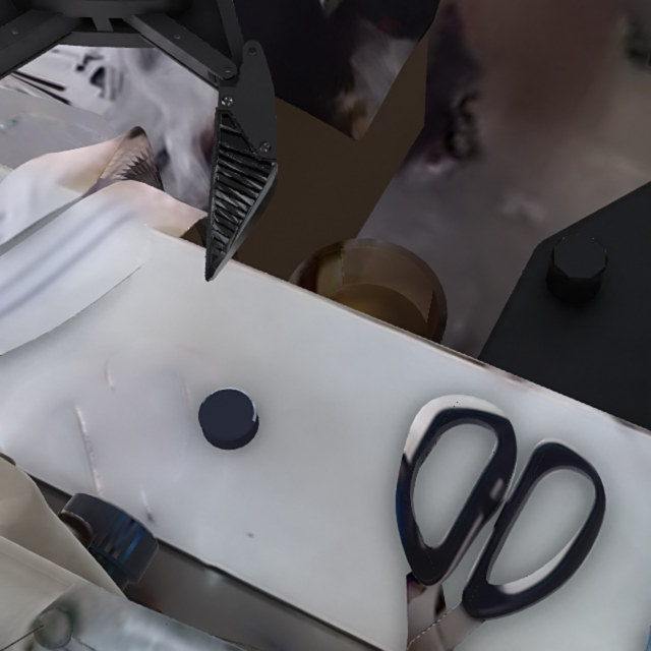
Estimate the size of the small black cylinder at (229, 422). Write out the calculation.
True size ≈ 2.7 cm
Opposite edges: (219, 389), (238, 448)
Size in pixels = √((238 - 219)² + (448 - 389)²) = 62 px
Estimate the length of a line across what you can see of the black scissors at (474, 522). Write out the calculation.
True size ≈ 8.5 cm
Opposite edges: (396, 522), (603, 522)
Size in pixels = 603 - 396 = 207 px
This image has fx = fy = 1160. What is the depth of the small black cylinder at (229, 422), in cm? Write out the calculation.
Distance = focal length · true size / size in pixels = 1160 · 2.7 / 62 = 50.5 cm
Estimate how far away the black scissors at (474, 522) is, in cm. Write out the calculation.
Distance = focal length · true size / size in pixels = 1160 · 8.5 / 207 = 47.6 cm
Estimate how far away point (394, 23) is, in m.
1.11
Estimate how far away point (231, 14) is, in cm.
48.3
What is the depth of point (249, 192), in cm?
47.2
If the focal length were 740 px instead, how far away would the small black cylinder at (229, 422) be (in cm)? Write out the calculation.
Distance = focal length · true size / size in pixels = 740 · 2.7 / 62 = 32.2 cm
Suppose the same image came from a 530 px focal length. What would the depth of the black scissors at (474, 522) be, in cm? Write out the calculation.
Distance = focal length · true size / size in pixels = 530 · 8.5 / 207 = 21.8 cm
